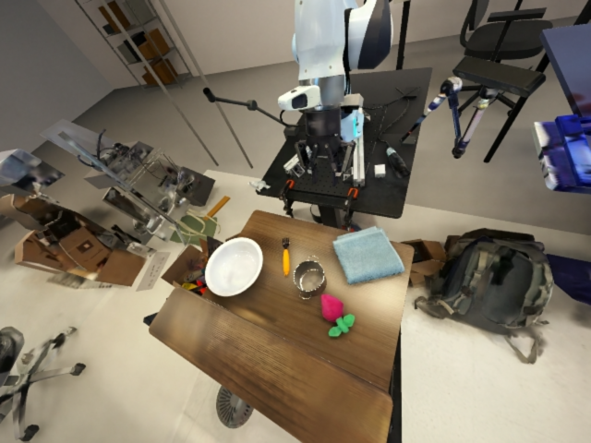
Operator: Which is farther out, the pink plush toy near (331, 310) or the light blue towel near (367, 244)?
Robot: The light blue towel
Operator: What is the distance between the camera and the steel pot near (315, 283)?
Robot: Approx. 69.8 cm
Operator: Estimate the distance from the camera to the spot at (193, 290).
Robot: Approx. 74.1 cm
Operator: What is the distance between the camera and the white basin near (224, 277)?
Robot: Approx. 78.4 cm
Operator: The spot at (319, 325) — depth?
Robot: Approx. 62.8 cm
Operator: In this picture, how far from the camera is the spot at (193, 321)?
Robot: Approx. 59.3 cm
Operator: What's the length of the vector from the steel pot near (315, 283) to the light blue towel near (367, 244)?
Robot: Approx. 21.3 cm
